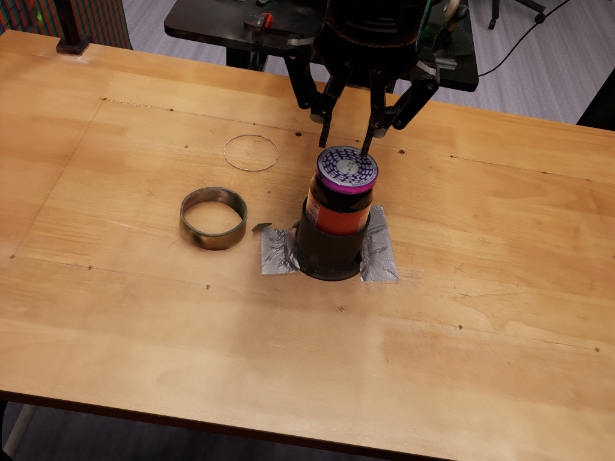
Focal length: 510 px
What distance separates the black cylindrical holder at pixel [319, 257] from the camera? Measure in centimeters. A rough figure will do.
About 59 cm
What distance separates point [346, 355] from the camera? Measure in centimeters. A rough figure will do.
About 54 cm
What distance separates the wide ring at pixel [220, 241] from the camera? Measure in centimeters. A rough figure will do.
About 60 cm
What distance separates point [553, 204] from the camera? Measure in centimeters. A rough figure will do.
About 74 cm
